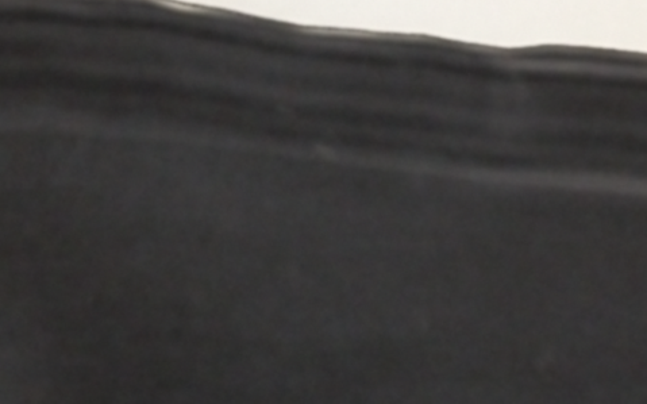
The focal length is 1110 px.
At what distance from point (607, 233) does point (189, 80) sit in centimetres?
2.8

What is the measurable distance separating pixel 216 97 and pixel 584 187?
0.024 meters

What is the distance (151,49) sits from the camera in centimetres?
6.9

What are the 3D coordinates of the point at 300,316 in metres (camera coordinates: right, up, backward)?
(-0.001, -0.007, -0.067)

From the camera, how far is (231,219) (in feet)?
0.229

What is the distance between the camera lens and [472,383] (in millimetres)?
65

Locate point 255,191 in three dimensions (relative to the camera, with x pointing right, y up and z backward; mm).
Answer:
(-4, 1, -70)

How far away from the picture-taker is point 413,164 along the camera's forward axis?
70mm

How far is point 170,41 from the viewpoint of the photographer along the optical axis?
69 millimetres

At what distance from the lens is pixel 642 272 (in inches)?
2.62

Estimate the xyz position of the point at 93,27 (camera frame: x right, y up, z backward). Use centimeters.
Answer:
(-1.4, 1.1, -6.9)

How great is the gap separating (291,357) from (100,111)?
20 millimetres

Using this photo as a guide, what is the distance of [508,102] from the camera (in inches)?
2.60

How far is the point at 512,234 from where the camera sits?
0.068 m

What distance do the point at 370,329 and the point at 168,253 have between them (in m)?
0.013

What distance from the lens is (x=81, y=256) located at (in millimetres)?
70
